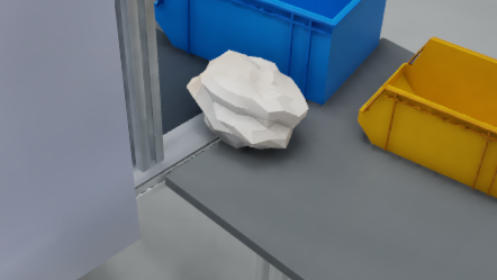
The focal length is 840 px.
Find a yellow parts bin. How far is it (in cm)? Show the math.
Location: (489, 98)
Opposite edges: (432, 170), (482, 54)
Apparent size = √((482 − 432)² + (170 − 54)²) = 126 px
True size ≈ 13.2 cm
Depth = focal length × true size ÷ apparent size = 840 × 13.2 ÷ 126 = 88.0 cm
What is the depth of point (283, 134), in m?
0.847
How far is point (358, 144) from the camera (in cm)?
88.8
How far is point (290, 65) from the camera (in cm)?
92.6
